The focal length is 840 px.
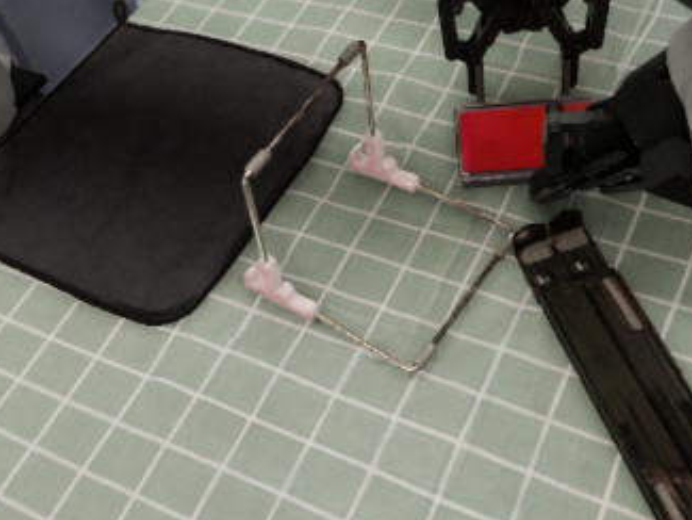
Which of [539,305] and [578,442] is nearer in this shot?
[578,442]

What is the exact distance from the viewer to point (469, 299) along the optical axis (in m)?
0.627

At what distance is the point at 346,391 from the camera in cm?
60.5

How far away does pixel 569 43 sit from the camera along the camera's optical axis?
0.687 meters

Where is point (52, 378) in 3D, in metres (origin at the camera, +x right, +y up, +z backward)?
(-0.225, -0.090, -0.651)

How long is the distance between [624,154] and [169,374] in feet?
1.194

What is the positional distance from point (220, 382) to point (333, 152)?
234 millimetres

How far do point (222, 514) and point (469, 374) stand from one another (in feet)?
0.633

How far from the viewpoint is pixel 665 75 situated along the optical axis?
52.0cm

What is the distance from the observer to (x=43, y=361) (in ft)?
2.169

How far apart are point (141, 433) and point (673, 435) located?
1.182 ft

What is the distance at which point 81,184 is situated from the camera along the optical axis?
0.761 metres

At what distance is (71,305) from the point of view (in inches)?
27.11

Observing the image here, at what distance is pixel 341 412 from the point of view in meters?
0.595

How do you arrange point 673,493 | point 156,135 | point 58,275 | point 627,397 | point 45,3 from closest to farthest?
point 673,493, point 627,397, point 58,275, point 156,135, point 45,3

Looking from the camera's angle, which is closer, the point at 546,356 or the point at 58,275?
the point at 546,356

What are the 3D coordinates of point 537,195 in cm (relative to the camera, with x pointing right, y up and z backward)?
(14.9, 5.1, -65.3)
